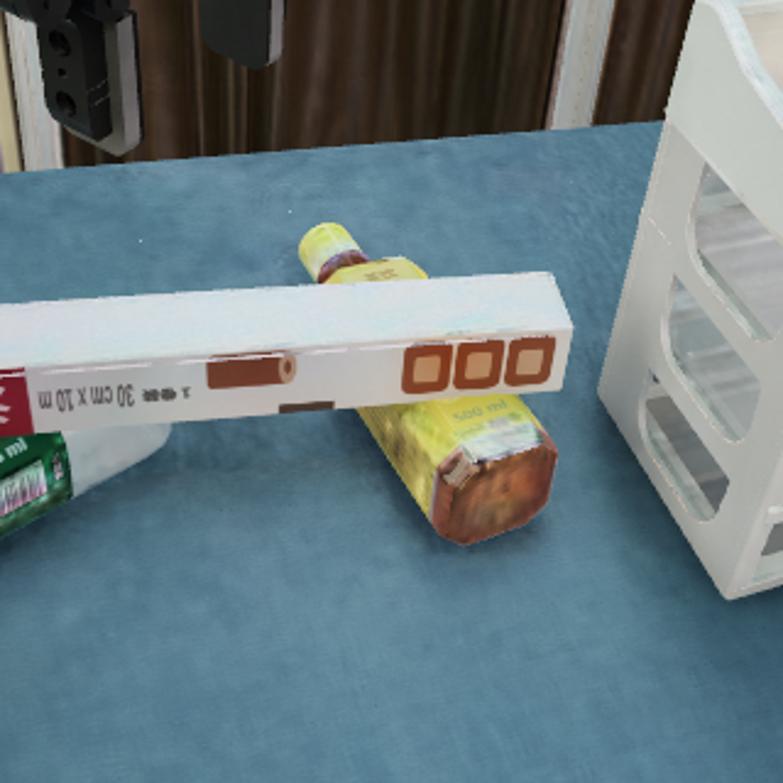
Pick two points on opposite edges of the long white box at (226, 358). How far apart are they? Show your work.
Actual size ≈ 5.8 cm
Edges: (221, 291), (232, 418)
Apparent size = sqrt((232 - 221)^2 + (418 - 291)^2) = 127 px
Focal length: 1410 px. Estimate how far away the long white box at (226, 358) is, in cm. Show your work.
Distance from the camera = focal length * actual size / apparent size = 1410 * 5.8 / 127 = 64.4 cm
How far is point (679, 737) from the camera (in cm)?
62.8
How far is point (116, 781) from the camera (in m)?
0.576
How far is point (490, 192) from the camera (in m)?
0.908
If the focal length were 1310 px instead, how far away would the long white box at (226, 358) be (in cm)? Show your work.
Distance from the camera = focal length * actual size / apparent size = 1310 * 5.8 / 127 = 59.8 cm
